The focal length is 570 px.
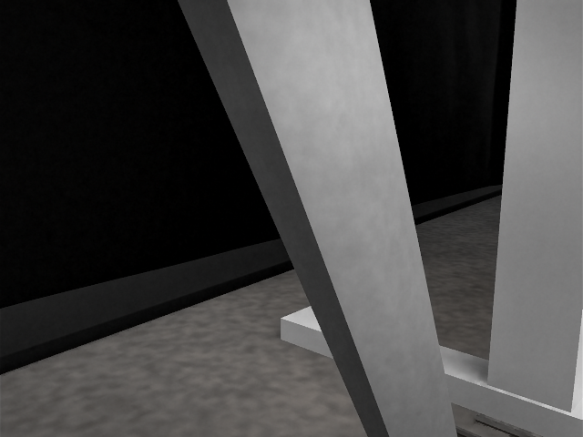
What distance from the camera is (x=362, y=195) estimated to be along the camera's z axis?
21.8 centimetres

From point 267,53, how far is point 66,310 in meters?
0.72

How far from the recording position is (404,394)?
25.4 cm

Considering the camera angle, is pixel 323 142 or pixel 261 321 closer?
pixel 323 142

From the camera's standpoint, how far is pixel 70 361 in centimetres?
69.4

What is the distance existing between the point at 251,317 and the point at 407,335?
60.9cm

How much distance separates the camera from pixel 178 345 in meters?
0.74

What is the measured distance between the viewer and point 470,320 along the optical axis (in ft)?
2.73

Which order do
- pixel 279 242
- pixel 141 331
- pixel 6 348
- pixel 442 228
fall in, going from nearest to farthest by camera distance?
pixel 6 348
pixel 141 331
pixel 279 242
pixel 442 228

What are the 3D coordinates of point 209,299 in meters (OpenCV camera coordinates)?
(-0.132, 0.131, 0.912)

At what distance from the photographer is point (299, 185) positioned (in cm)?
20.2

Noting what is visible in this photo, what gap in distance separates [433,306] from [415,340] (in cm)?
65.8

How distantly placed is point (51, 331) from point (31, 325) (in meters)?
0.04

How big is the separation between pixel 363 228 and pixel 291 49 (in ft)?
0.24

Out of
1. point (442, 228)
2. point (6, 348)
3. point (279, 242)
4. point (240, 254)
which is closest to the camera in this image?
point (6, 348)

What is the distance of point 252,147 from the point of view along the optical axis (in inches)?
9.24

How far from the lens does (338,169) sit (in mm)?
208

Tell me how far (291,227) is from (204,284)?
71.1cm

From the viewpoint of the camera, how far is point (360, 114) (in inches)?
8.53

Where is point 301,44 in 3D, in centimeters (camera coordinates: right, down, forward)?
(0.3, -5.8, 18.9)

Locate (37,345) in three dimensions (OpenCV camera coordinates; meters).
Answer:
(-0.310, 0.155, 0.693)

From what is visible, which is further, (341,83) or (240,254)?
(240,254)

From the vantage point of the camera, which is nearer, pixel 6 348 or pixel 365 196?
pixel 365 196
